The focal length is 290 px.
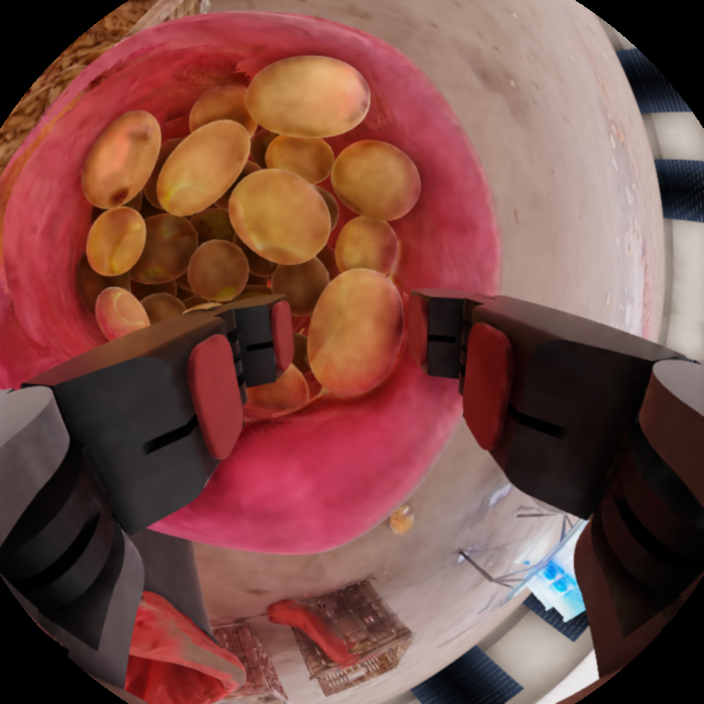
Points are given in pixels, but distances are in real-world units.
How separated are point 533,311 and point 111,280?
0.764 feet

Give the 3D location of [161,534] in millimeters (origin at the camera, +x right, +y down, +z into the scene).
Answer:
(-289, 278, 306)

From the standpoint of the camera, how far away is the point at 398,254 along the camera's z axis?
0.716 feet

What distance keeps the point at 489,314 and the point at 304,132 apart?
0.150 meters

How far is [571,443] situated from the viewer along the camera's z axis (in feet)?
0.157

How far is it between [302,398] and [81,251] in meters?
0.193

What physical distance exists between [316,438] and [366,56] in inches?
8.64

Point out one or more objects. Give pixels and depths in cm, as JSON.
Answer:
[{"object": "potato", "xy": [344, 338], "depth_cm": 16.6}, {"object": "brown crate", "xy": [345, 611], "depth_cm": 65.9}]

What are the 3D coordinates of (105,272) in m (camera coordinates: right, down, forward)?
(-0.147, -0.047, 0.123)

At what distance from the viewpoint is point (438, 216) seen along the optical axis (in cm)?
18.4

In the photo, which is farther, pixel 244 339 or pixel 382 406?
pixel 382 406

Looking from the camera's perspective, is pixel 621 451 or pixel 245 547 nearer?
pixel 621 451

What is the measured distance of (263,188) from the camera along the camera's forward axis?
0.139 meters

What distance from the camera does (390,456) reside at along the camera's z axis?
0.140 metres

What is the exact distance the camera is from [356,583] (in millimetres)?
773

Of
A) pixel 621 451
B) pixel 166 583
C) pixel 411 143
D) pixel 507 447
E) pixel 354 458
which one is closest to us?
pixel 621 451

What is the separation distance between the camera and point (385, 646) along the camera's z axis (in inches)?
20.43

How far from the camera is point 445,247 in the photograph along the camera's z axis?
7.30 inches
